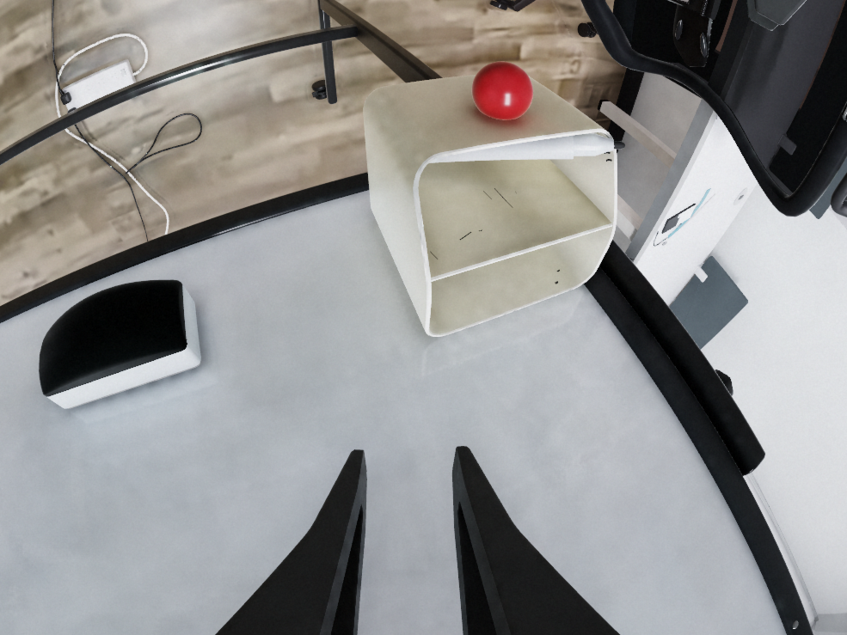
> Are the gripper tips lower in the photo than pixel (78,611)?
No.
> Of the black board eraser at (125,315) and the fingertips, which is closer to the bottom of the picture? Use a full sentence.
The fingertips are nearer the bottom of the picture than the black board eraser at (125,315).
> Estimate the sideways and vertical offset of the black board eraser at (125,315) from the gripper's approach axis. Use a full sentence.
The in-plane displacement from the gripper axis to the black board eraser at (125,315) amounts to 6.0 in to the left and 0.4 in down.
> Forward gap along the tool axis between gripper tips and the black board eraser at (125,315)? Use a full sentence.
The black board eraser at (125,315) lies ahead of the gripper tips, along the gripper axis, by 3.2 in.
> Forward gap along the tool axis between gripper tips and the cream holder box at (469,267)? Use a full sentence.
The cream holder box at (469,267) lies ahead of the gripper tips, along the gripper axis, by 3.9 in.
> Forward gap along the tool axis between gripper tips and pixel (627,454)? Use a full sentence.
Pixel (627,454) lies ahead of the gripper tips, along the gripper axis, by 1.6 in.
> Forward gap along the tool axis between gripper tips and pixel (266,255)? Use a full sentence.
Pixel (266,255) lies ahead of the gripper tips, along the gripper axis, by 6.7 in.
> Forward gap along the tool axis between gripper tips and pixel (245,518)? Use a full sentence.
Pixel (245,518) lies ahead of the gripper tips, along the gripper axis, by 0.5 in.
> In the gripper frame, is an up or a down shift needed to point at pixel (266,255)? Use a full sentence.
To aim directly at pixel (266,255), the end effector must shift, in its own frame, down.
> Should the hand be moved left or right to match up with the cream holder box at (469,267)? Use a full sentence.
For alignment with the cream holder box at (469,267), the direction of travel is right.
